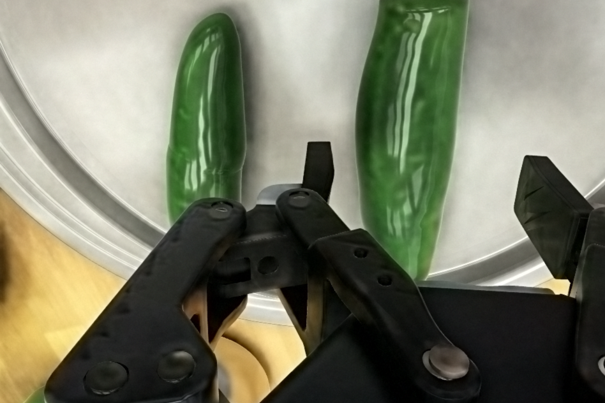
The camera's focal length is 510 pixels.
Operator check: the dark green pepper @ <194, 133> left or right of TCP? Left
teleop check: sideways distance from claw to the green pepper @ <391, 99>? 9 millimeters left
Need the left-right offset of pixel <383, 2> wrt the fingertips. 13 millimeters left
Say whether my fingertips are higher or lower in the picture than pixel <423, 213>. Higher
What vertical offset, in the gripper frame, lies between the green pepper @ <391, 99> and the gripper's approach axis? 19 millimeters up
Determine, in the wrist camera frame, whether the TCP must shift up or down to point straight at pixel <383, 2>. Up
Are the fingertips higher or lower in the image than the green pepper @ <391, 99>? Lower
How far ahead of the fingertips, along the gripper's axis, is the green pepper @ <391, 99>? 15 millimeters
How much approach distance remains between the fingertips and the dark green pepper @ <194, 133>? 24 millimeters
